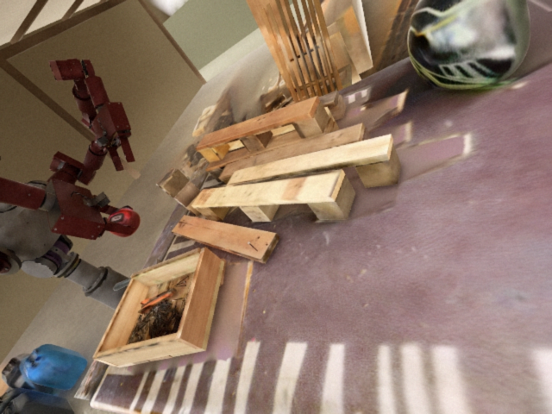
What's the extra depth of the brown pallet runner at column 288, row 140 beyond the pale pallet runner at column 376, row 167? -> 0.298 m.
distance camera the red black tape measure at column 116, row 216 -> 0.697 m.
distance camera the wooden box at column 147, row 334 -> 0.753 m.
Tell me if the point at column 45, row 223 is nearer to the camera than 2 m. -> Yes.
